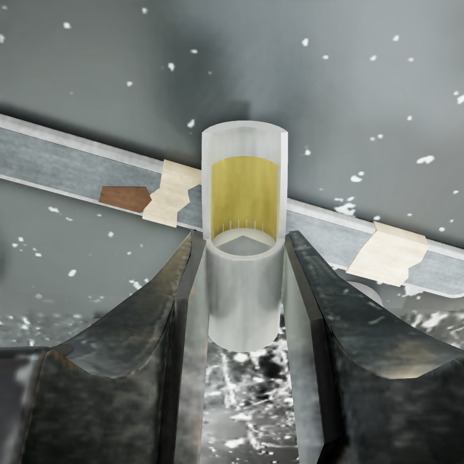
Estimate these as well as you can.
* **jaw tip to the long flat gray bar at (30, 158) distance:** 6.4 cm
